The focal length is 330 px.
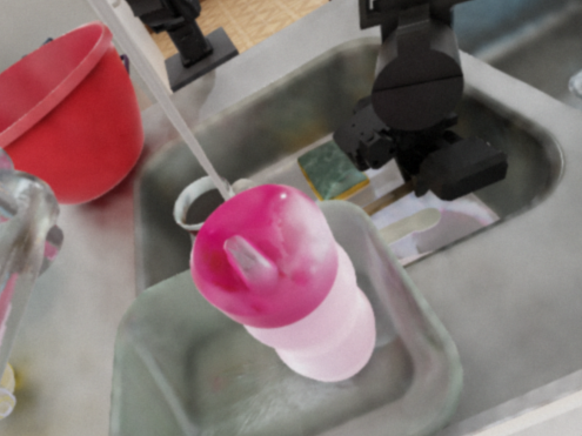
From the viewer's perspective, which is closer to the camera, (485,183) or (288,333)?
(288,333)

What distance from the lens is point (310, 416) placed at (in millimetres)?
214

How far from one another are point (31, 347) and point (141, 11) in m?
0.518

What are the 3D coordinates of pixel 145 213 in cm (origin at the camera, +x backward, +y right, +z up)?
(-42.3, -19.6, 0.6)

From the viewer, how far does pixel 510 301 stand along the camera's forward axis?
0.731ft

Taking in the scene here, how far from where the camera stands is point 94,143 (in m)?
0.367

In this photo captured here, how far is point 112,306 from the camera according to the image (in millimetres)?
327

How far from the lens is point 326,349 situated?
165 millimetres

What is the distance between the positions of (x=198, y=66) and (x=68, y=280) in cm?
43.4

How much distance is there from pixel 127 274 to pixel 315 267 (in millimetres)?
299

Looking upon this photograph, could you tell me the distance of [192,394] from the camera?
24.3 cm

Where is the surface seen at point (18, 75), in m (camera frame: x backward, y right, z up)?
(-0.465, -0.413, 0.215)

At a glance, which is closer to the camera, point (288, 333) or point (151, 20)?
point (288, 333)

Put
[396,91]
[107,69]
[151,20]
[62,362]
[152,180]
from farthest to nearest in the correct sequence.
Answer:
[151,20]
[152,180]
[107,69]
[62,362]
[396,91]

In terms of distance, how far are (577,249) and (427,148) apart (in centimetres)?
15.2

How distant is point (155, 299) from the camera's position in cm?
23.2

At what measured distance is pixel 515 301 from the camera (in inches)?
8.75

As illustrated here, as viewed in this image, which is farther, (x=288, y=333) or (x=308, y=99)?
(x=308, y=99)

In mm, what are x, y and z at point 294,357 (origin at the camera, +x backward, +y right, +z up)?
(-179, 1, -77)

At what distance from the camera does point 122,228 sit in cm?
39.6

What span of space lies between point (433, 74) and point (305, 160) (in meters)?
0.306

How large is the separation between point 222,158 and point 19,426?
40.4cm

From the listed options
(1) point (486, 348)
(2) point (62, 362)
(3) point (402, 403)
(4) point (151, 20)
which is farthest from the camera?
(4) point (151, 20)
